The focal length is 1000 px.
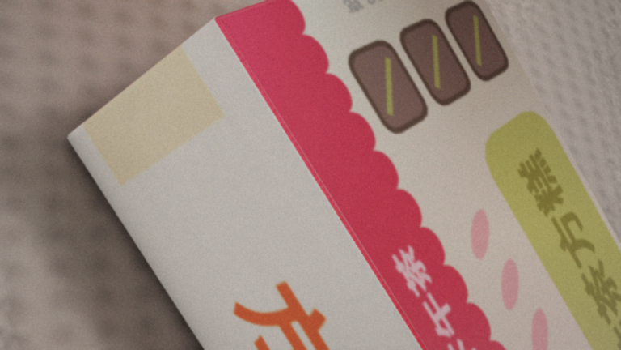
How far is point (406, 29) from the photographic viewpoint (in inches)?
9.53

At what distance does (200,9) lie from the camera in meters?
0.288

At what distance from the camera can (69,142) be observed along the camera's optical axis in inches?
9.49

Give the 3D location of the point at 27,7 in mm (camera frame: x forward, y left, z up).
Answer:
(248, 70, 41)

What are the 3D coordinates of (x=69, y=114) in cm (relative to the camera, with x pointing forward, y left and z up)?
(24.4, 5.9, 1.5)

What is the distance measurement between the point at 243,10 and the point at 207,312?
7.5 centimetres

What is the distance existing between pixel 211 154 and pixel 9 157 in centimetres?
5.0

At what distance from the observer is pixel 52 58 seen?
247 millimetres

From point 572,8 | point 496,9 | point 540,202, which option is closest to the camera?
point 540,202

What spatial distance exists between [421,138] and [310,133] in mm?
36

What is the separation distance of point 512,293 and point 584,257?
0.036 meters

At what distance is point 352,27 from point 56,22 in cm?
7.8

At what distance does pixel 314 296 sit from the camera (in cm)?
21.5

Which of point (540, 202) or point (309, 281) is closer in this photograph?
point (309, 281)

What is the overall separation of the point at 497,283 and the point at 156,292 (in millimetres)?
81

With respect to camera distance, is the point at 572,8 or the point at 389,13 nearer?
the point at 389,13

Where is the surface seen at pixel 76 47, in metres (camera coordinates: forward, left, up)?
(0.253, 0.059, 0.032)

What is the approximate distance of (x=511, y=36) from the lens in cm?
40.2

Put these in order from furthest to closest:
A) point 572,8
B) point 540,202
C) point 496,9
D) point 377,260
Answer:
point 572,8, point 496,9, point 540,202, point 377,260

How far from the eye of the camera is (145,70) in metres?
0.266

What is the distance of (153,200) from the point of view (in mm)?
232

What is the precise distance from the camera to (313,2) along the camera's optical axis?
8.73 inches
